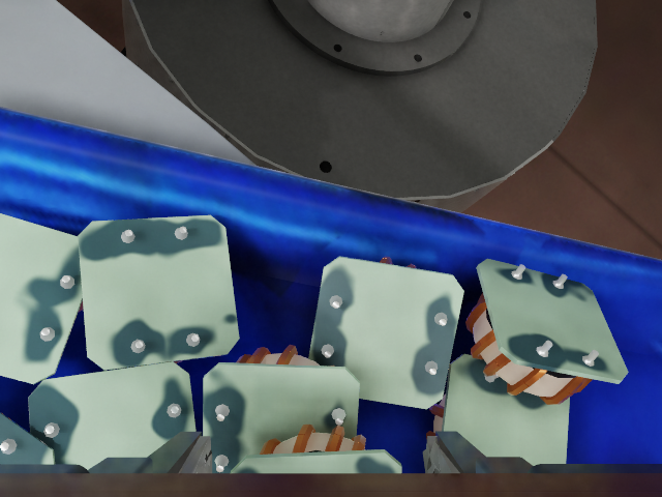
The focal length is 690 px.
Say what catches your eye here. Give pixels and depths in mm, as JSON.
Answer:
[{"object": "toroid coil", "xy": [179, 295], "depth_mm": 170}]

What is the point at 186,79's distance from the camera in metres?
0.657

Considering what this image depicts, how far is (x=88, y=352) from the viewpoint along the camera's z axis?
16.0 centimetres

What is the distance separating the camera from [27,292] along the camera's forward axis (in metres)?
0.162

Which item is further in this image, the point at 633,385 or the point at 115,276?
the point at 633,385

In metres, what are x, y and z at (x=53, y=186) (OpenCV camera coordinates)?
(-0.071, -0.016, 0.177)

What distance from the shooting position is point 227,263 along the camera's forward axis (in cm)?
17.6

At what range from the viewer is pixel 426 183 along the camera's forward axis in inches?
27.25

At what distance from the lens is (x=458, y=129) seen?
2.362 feet

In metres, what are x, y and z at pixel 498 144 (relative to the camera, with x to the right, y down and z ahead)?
(0.176, -0.110, 0.728)

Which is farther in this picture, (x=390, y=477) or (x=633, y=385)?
(x=633, y=385)

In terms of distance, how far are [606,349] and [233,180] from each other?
10.6 cm

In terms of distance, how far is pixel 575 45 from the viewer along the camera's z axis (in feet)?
2.604

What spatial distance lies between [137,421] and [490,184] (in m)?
0.602

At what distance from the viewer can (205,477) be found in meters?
0.061

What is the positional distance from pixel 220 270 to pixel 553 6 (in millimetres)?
746

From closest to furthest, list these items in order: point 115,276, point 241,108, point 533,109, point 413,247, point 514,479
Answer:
point 514,479
point 115,276
point 413,247
point 241,108
point 533,109
